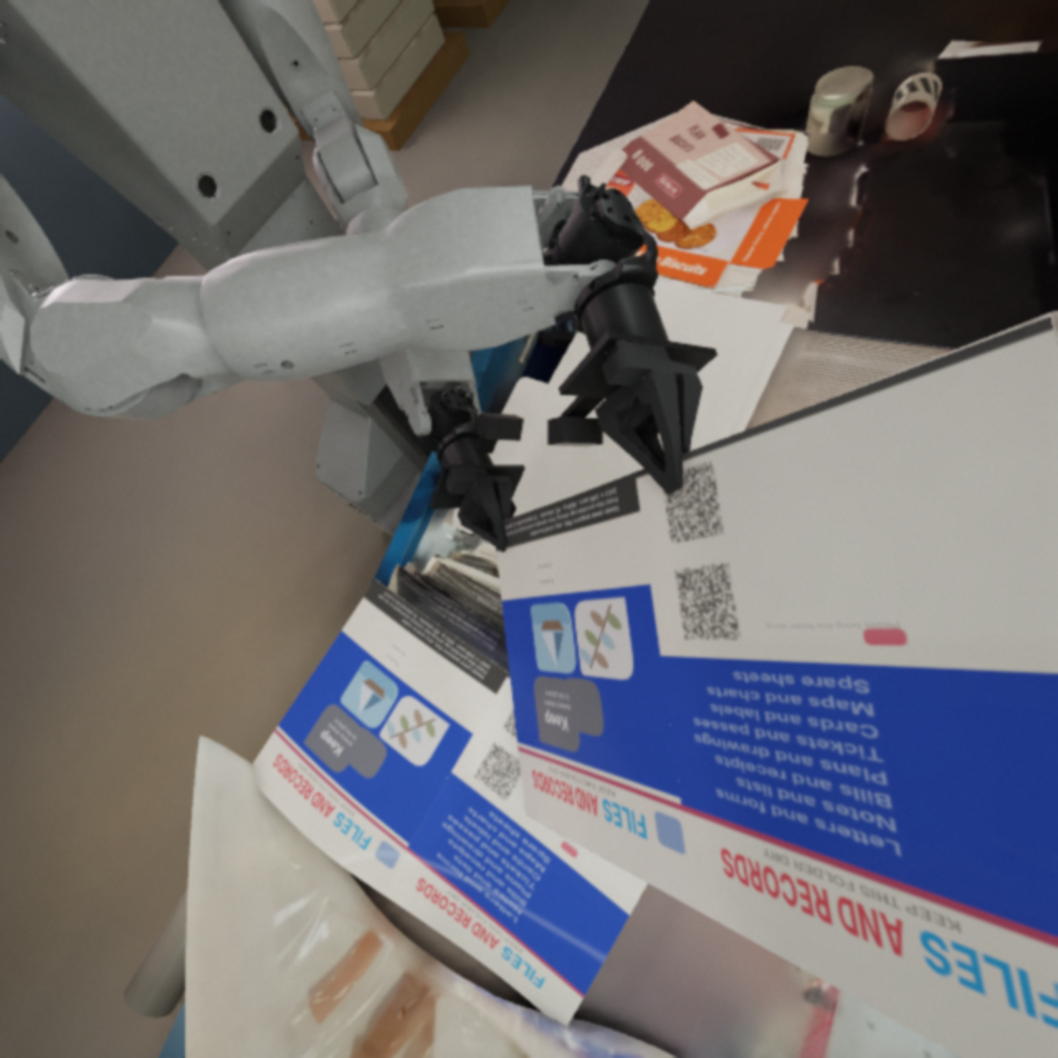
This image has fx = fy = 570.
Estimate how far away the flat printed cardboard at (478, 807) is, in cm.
69.6
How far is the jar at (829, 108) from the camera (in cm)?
119.1
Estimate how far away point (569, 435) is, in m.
0.478
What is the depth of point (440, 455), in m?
0.695
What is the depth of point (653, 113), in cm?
149.3
